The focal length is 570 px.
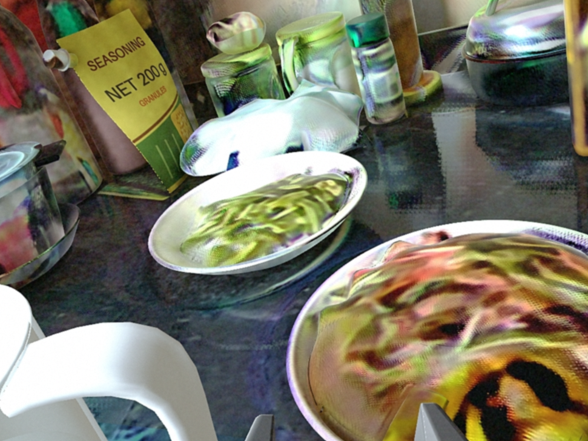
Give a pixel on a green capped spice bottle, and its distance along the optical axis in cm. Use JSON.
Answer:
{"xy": [383, 59], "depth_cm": 56.4}

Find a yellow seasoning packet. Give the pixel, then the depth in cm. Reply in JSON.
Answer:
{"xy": [145, 117], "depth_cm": 60.9}

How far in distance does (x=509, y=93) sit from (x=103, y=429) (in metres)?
0.439

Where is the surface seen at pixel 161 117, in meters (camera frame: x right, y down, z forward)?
(-0.145, -0.113, 0.624)

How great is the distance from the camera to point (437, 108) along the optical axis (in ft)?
1.946

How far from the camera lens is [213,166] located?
58.7 centimetres

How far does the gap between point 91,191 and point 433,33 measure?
1.460 feet

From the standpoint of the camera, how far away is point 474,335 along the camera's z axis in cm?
24.2

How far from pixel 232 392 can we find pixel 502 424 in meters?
0.156

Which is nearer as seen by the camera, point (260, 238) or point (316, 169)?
point (260, 238)

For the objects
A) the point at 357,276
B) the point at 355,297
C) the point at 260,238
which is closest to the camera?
the point at 355,297

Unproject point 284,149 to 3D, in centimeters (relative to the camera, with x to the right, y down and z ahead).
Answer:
(-0.9, -6.7, 54.1)

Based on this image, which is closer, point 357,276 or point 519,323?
point 519,323

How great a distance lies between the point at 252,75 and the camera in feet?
2.138

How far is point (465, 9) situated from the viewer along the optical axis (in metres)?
0.653

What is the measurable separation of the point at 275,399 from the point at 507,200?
220 mm

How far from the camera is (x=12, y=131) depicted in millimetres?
598

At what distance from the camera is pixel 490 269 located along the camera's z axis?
10.71 inches

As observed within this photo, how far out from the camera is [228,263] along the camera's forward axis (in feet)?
1.283
